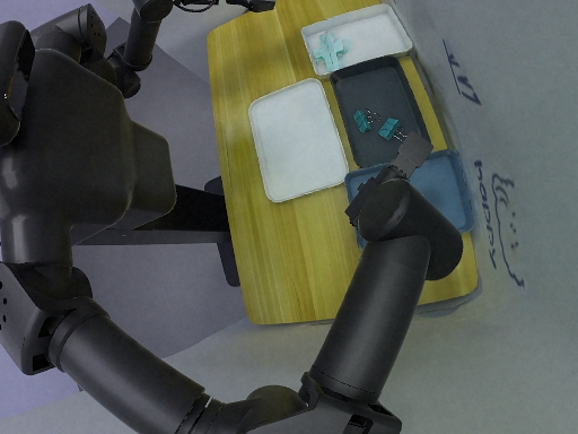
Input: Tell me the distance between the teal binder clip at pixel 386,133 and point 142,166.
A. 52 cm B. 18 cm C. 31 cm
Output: A
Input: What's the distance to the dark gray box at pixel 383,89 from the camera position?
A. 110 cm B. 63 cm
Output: B
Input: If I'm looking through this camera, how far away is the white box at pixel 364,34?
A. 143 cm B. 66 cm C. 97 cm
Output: B
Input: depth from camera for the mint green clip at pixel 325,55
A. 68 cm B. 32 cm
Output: A
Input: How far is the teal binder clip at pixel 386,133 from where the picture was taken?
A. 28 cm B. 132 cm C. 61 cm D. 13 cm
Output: C
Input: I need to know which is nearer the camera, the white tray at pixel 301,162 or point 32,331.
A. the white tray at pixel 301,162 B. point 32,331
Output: B
